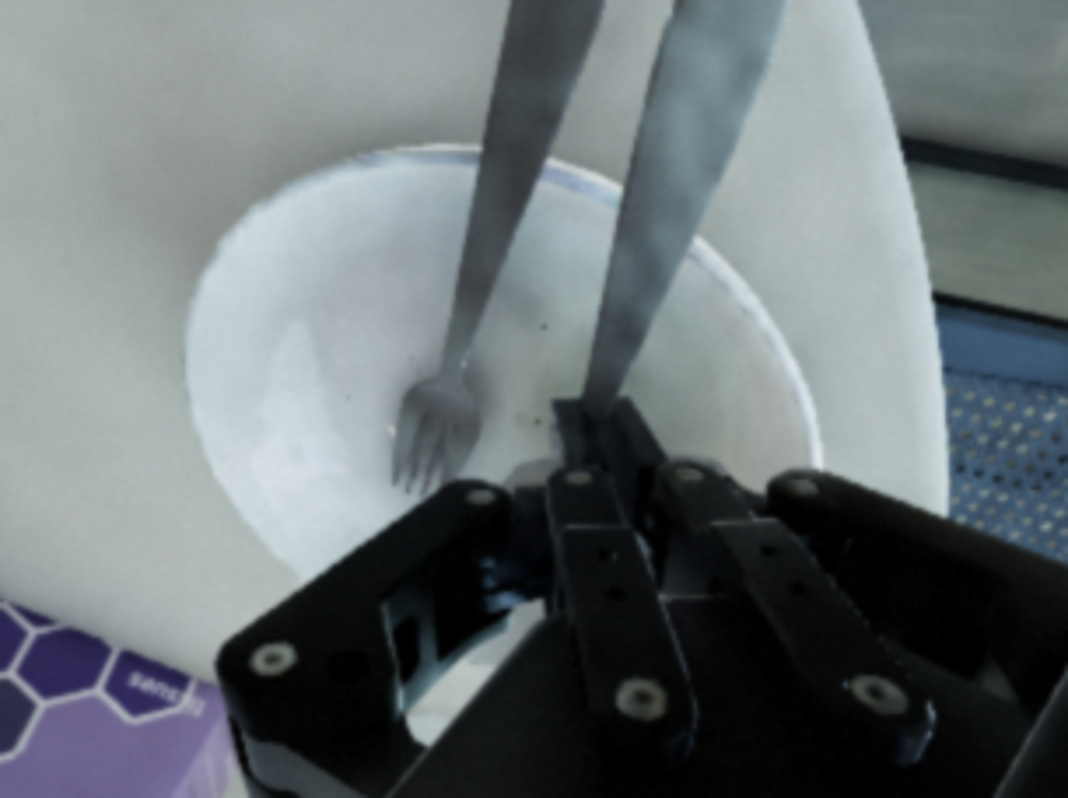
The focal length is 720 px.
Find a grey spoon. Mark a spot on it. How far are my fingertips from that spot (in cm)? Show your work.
Where the fingertips would meet: pixel (589, 434), depth ≈ 17.4 cm
Grey spoon: pixel (684, 127), depth ≈ 9.8 cm
Forward = object depth − fingertip depth = 9.8 − 17.4 = -7.6 cm
Right of the fingertips ≈ 0.0 cm
Down from the fingertips ≈ -3.5 cm
Straight-line distance = √(forward² + right² + down²) = √((-7.6)² + 0.0² + (-3.5)²) = 8.4 cm
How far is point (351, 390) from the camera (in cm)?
24.7
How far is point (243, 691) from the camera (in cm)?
8.7
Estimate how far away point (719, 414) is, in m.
0.204
